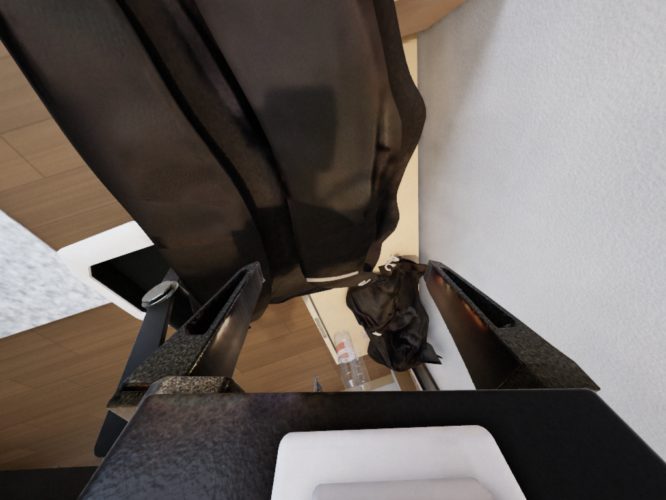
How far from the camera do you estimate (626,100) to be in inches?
5.65

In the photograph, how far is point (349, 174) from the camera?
153mm

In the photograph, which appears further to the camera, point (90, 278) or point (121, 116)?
point (90, 278)

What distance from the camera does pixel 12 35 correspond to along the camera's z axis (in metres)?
0.091

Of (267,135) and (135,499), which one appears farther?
(267,135)

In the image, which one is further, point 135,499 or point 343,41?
point 343,41

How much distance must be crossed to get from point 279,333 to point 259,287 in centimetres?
170.3

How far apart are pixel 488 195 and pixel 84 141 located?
0.407m

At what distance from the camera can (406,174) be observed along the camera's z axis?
434 millimetres

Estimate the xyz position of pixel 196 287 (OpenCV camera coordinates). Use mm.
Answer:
(-136, 37, 193)

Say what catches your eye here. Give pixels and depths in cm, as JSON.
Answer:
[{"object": "clear plastic bottle", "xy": [350, 367], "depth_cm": 57.4}]

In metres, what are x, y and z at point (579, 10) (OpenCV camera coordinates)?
(0.193, -0.187, 0.151)

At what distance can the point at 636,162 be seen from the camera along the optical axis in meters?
0.148

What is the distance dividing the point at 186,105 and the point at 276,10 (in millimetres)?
84

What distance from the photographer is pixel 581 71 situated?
0.160 metres

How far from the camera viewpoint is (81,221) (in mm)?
926

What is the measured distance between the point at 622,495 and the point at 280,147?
0.623ft

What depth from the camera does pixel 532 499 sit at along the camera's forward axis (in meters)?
0.031
